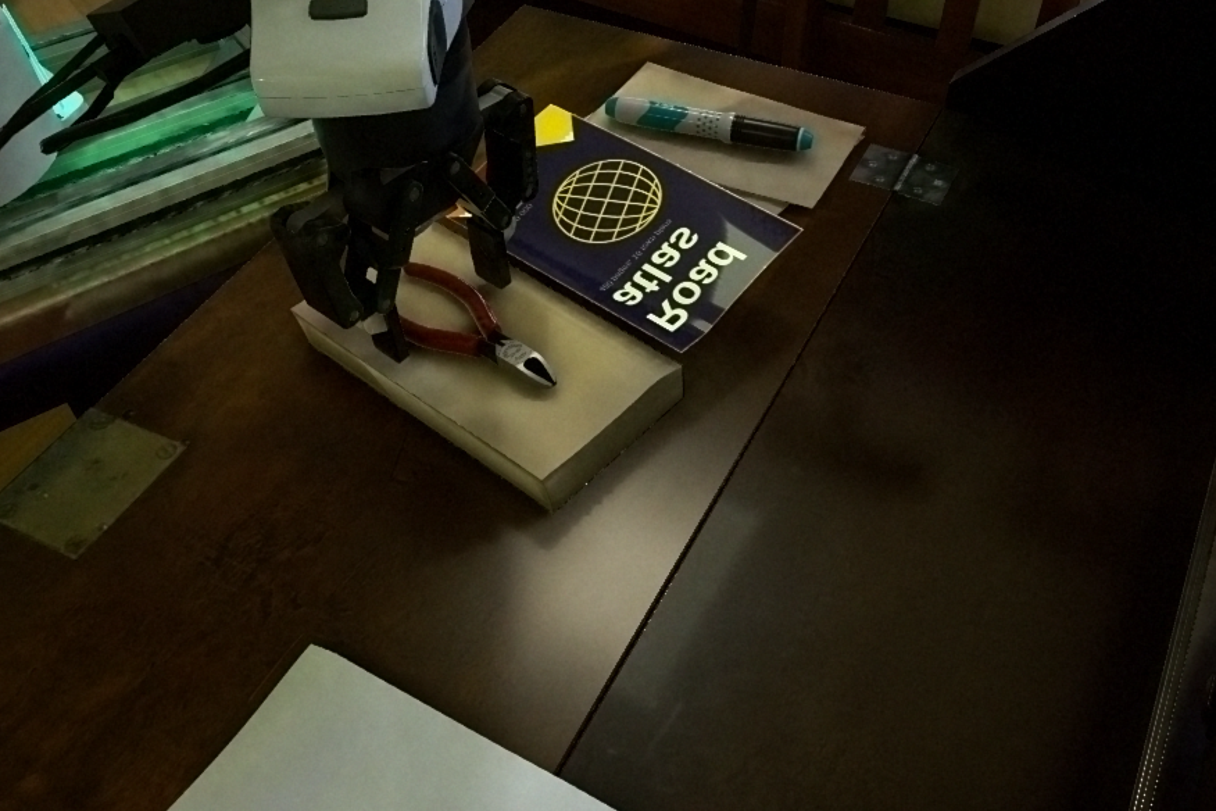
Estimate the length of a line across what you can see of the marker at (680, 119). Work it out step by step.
Real size ≈ 8.6 cm
Endpoints: (605, 108), (731, 127)
Size in pixels = √((731 - 605)² + (127 - 108)²) = 127 px
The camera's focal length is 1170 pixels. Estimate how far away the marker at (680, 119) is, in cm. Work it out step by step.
Distance from the camera = focal length · real size / size in pixels = 1170 · 8.6 / 127 = 79.2 cm
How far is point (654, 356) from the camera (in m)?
0.612
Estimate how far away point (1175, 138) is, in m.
0.740
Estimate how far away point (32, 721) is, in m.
0.513
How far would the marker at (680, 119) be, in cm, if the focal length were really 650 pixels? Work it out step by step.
Distance from the camera = focal length · real size / size in pixels = 650 · 8.6 / 127 = 44.0 cm
